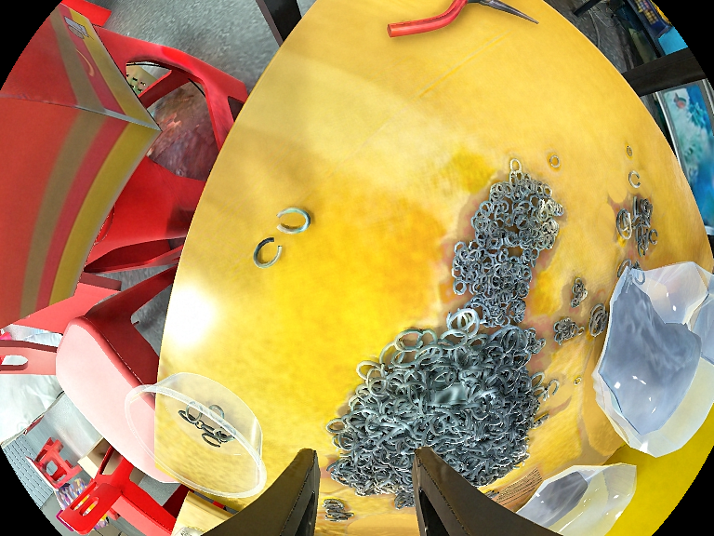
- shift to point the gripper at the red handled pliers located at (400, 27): Right: 2.1 centimeters, then up: 19.0 centimeters.
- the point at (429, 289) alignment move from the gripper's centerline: Right: 3.8 centimeters, then up: 3.9 centimeters.
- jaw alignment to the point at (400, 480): Right: 2.9 centimeters, then down: 10.7 centimeters.
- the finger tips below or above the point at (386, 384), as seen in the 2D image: Below.
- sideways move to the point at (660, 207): Right: 28.3 centimeters.
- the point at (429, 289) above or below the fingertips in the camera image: Above.
